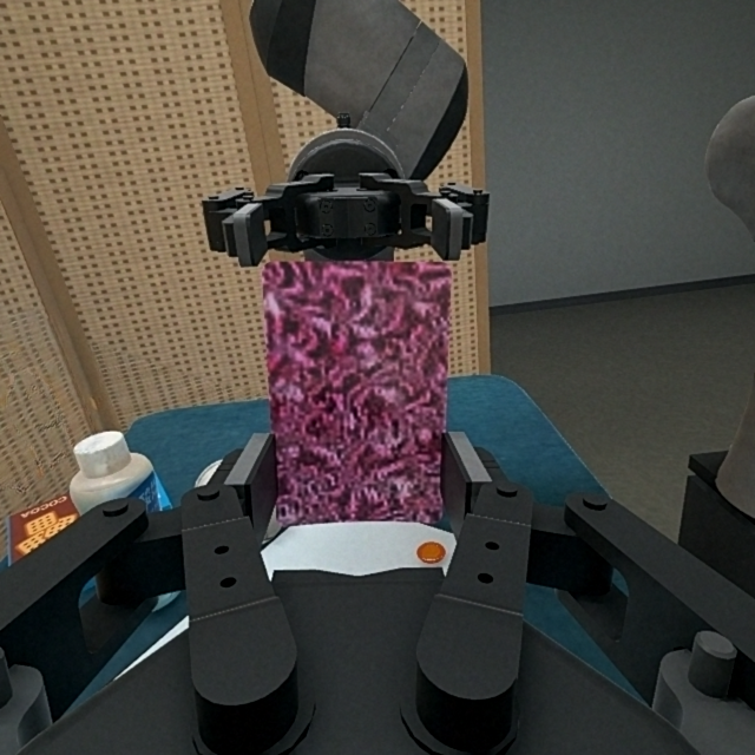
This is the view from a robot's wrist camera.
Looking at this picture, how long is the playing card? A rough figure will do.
Looks like 3 in.

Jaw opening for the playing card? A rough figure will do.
Looks like 2 in.

